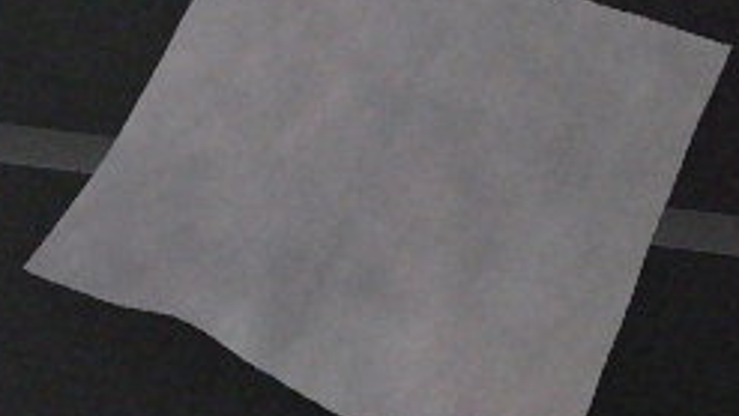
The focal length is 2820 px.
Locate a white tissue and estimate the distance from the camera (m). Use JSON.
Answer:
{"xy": [342, 205], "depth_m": 0.539}

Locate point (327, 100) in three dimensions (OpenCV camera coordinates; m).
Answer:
(-0.008, -0.021, 0.555)

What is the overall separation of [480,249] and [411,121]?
1.35 inches

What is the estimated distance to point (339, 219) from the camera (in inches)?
21.14

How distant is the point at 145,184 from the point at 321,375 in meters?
0.06

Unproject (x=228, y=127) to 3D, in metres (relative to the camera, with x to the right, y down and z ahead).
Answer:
(-0.027, -0.016, 0.551)

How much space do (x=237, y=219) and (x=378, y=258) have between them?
0.091ft

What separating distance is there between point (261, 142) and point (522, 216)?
0.05 m

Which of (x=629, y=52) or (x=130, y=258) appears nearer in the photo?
(x=130, y=258)

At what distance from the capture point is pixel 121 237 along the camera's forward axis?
1.730 ft

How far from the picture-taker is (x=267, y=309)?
1.707ft

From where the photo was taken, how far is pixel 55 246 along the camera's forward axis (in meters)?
0.52

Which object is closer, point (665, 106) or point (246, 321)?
point (246, 321)

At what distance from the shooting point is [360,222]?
0.54m

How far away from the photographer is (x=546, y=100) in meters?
0.56

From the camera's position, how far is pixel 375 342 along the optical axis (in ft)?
1.70

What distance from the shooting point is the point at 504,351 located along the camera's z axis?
1.703ft
